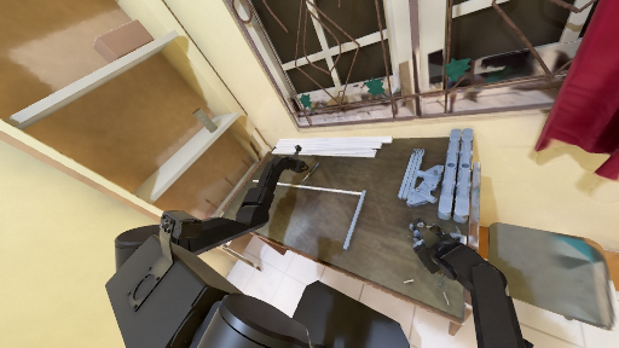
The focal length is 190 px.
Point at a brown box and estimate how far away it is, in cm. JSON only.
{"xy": [117, 45], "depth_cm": 92.0}
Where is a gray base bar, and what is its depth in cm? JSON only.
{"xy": [462, 185], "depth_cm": 67.7}
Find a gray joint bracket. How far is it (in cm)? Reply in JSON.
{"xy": [432, 173], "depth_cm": 77.1}
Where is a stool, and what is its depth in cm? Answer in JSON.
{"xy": [547, 264], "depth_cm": 90.0}
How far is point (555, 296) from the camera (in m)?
0.83
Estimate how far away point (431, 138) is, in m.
0.93
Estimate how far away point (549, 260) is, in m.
0.90
